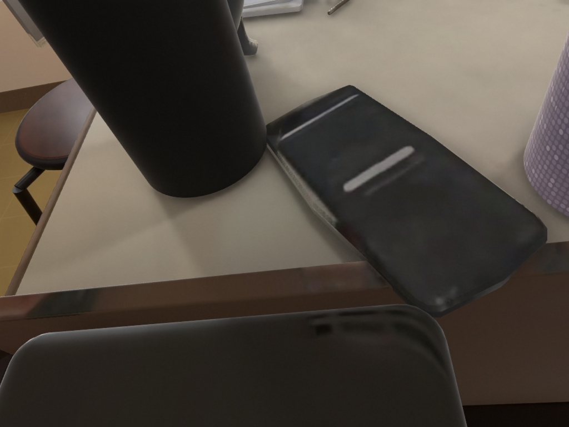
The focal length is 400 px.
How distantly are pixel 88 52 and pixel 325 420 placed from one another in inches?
7.89

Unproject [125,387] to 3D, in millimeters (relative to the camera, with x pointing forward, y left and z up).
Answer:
(186, 73, -80)

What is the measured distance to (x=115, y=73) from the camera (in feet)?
0.67

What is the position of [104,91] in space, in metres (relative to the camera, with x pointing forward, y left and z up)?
(0.217, 0.098, 0.066)

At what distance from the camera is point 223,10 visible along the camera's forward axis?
222 mm

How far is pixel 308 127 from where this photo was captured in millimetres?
295

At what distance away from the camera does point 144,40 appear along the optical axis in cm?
19.4

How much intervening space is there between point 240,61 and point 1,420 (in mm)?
226

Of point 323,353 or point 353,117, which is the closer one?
point 323,353

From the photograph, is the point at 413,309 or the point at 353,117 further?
the point at 353,117

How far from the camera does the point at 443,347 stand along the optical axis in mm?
175

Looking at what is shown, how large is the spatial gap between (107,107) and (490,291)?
22.5 cm

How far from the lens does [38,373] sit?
0.655 ft

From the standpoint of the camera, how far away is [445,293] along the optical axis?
0.615ft

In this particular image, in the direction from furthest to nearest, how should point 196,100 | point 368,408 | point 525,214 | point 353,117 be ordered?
point 353,117 → point 196,100 → point 525,214 → point 368,408

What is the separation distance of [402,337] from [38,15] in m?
0.22

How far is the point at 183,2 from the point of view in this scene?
194mm

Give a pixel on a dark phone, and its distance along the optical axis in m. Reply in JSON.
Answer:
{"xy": [345, 150], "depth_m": 0.269}
